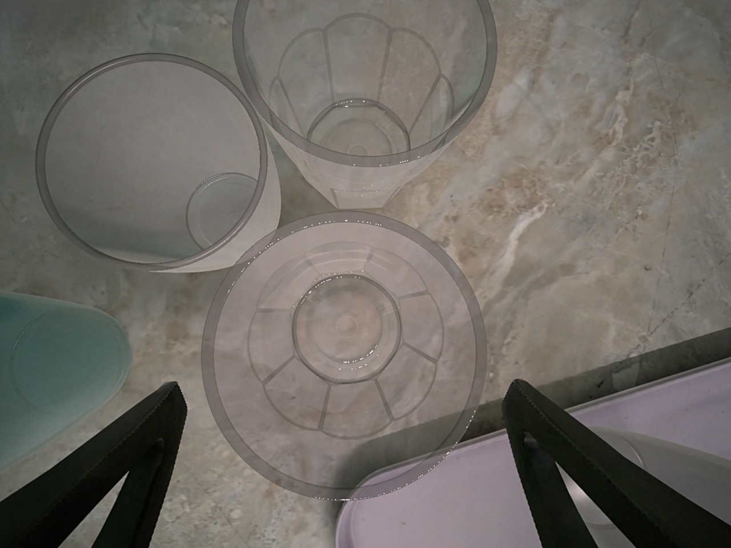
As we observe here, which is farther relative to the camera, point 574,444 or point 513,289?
point 513,289

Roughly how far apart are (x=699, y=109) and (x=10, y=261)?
41.0cm

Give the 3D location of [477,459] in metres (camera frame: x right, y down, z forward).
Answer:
(0.060, 0.101, 0.183)

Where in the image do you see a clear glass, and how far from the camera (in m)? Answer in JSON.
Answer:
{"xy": [112, 152], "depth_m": 0.134}

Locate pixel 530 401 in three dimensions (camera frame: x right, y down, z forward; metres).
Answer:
(0.045, 0.034, 0.091)

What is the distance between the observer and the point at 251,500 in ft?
0.586

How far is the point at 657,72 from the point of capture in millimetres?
210

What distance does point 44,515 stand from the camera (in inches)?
2.20

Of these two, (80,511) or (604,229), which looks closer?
(80,511)

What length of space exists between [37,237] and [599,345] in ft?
1.047

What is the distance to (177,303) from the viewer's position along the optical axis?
184mm

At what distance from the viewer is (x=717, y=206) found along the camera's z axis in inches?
8.11

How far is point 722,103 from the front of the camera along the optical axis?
0.693ft

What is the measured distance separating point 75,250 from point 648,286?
1.070 ft

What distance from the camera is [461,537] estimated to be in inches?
7.06

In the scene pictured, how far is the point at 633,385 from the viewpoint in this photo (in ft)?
0.639

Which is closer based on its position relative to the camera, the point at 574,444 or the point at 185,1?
the point at 574,444

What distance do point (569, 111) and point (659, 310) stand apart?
0.428ft
